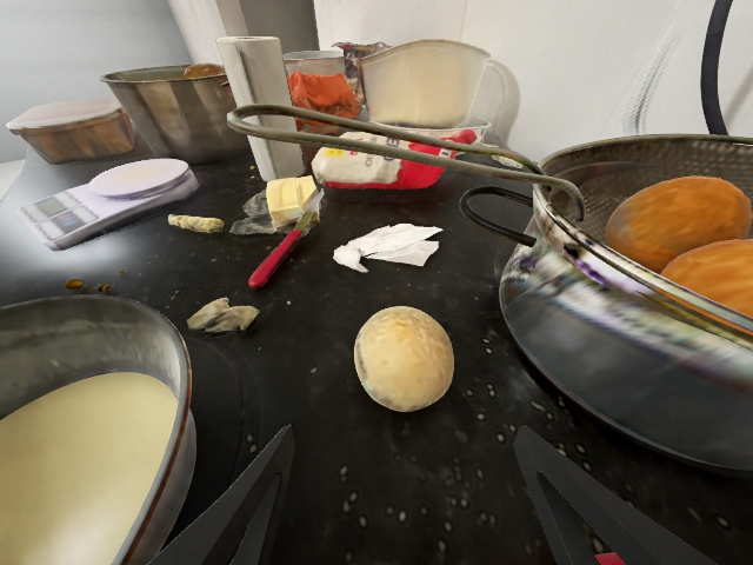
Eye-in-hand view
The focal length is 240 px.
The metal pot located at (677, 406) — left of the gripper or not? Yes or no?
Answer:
no
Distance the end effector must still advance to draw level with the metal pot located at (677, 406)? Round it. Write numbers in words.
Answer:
three centimetres
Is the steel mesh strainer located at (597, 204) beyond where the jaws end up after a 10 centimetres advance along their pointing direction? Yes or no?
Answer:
yes
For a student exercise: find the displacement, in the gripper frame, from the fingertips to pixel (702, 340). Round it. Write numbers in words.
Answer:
fourteen centimetres right / three centimetres up / two centimetres forward
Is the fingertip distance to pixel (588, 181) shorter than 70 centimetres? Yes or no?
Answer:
yes
